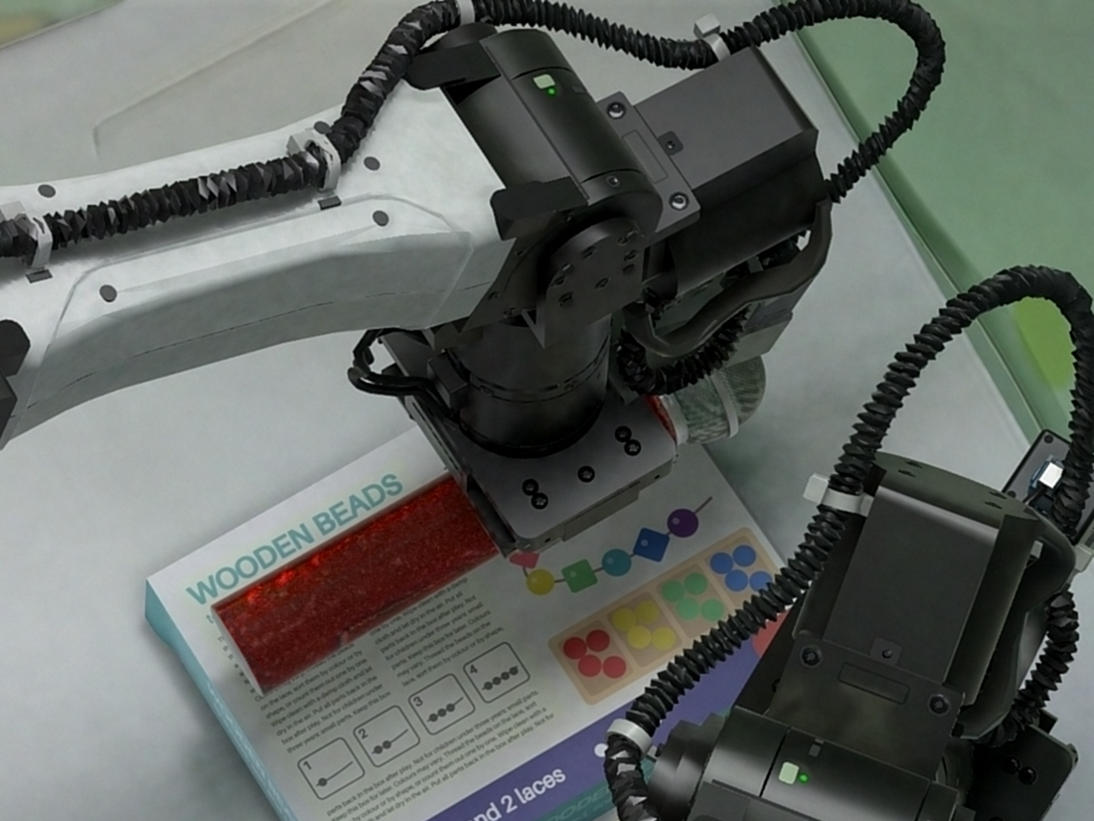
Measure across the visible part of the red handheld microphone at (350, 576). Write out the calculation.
Physical span ≈ 3.7 cm
Edge pixels: (327, 539), (380, 626)
Apparent span = √((380 − 327)² + (626 − 539)²) = 102 px
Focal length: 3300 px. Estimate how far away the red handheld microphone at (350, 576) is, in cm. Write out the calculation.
Distance from the camera = focal length × physical span / apparent span = 3300 × 3.7 / 102 = 119.7 cm
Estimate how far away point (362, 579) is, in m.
1.202
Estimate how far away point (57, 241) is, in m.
0.875
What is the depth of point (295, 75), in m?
1.406
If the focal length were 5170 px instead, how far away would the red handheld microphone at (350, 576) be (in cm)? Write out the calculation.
Distance from the camera = focal length × physical span / apparent span = 5170 × 3.7 / 102 = 187.5 cm
